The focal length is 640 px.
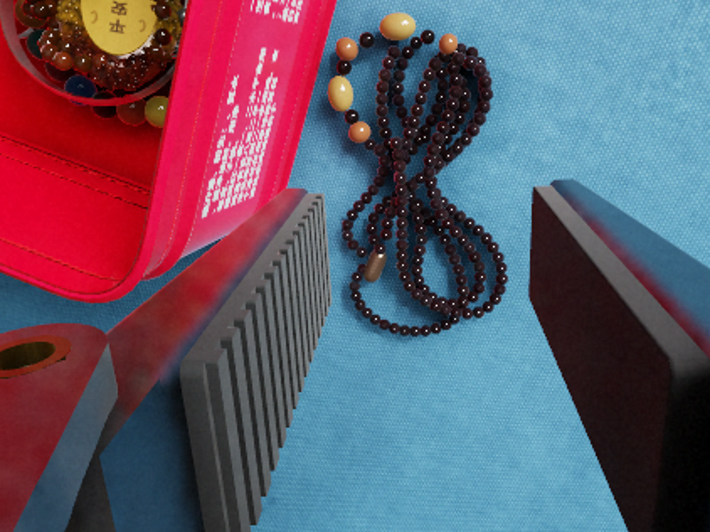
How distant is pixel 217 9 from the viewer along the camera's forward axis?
0.11 metres

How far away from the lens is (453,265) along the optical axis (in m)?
0.17

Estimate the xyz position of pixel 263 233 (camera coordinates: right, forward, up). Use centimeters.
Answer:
(-1.2, 8.4, 0.4)

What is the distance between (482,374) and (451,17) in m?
0.10

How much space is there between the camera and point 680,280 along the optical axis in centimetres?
6.0

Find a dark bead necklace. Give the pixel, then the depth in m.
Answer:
(460, 90), 0.156 m

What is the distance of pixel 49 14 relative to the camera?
158 millimetres

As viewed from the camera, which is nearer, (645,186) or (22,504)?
(22,504)

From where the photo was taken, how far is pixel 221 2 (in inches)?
4.29

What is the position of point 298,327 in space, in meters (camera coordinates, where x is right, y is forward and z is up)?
(-0.007, 0.085, -0.008)

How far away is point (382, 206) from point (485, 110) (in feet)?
0.12

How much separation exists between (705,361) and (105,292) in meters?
0.10

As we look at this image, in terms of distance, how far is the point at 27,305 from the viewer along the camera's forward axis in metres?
0.21

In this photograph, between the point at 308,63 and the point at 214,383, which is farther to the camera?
the point at 308,63

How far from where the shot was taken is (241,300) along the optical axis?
6.4 centimetres

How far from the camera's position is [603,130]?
0.509 ft

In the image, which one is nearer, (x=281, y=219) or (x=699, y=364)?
(x=699, y=364)
